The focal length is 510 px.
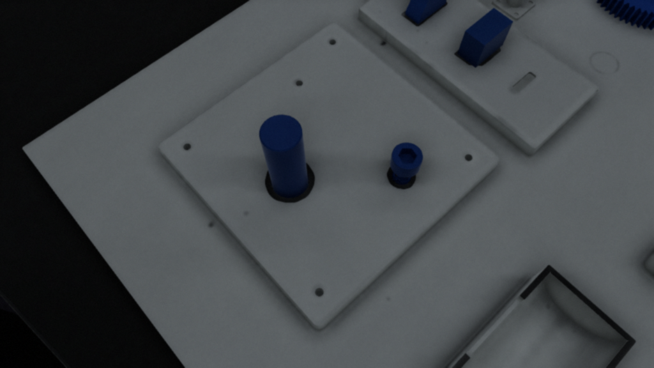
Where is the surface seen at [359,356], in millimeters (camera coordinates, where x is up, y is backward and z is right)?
(-68, -200, 13)

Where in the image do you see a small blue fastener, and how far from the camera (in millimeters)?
[407, 153], 213 millimeters

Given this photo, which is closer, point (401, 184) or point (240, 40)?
point (401, 184)

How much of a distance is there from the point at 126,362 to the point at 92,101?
134mm

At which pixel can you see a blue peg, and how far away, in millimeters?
(284, 144), 184 millimeters

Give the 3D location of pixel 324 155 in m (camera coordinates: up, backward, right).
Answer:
(0.013, -0.229, -0.001)

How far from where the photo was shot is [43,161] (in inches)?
9.39

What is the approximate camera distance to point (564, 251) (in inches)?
8.57

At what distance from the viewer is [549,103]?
0.240 meters

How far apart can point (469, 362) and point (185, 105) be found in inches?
6.86

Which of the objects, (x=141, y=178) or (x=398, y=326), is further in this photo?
(x=141, y=178)

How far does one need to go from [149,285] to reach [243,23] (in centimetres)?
14.6

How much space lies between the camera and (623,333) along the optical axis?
0.183m

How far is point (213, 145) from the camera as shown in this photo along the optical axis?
0.231 m

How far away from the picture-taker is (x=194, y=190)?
0.226m

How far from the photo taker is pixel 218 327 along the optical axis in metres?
0.205

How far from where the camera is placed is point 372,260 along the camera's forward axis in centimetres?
20.7

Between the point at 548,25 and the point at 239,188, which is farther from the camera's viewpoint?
the point at 548,25

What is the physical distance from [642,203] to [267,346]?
176mm
